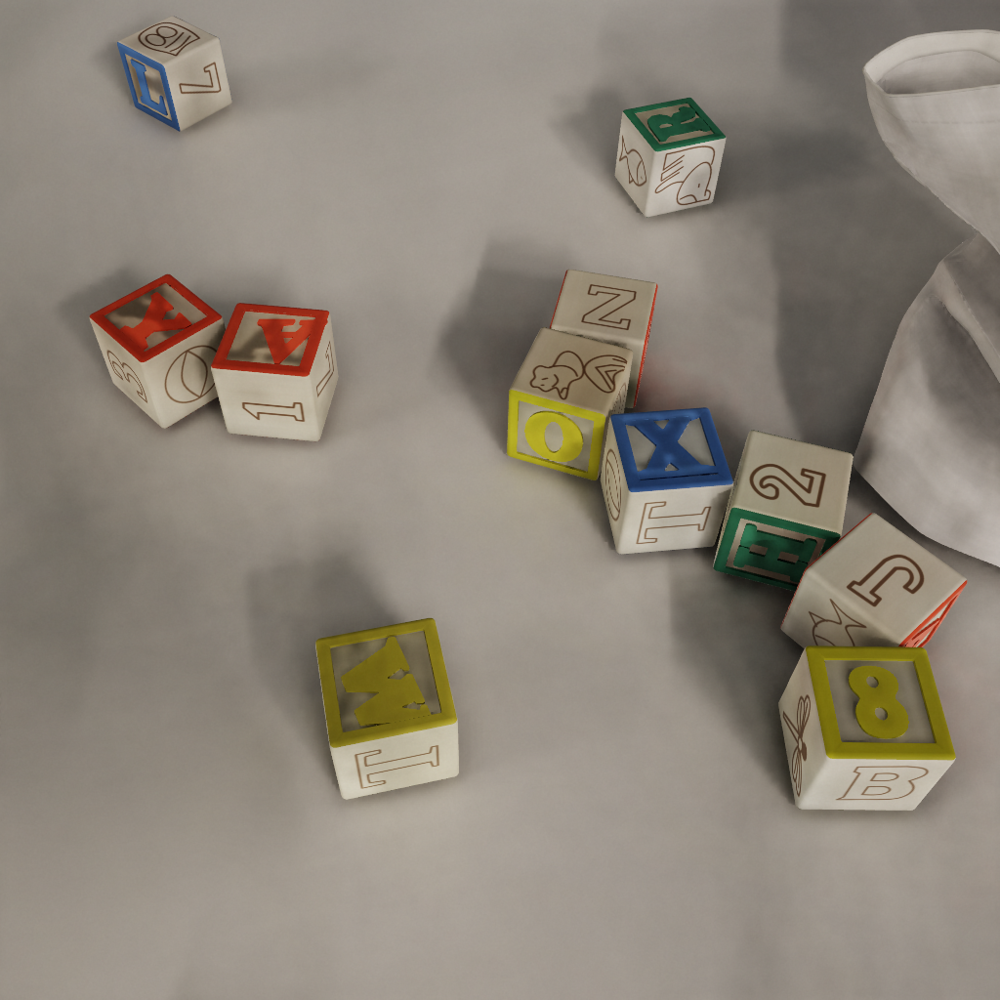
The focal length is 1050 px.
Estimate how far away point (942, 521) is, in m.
0.305
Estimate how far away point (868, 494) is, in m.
0.326
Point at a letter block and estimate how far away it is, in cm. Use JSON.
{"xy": [372, 720], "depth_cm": 24.1}
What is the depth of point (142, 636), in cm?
28.9
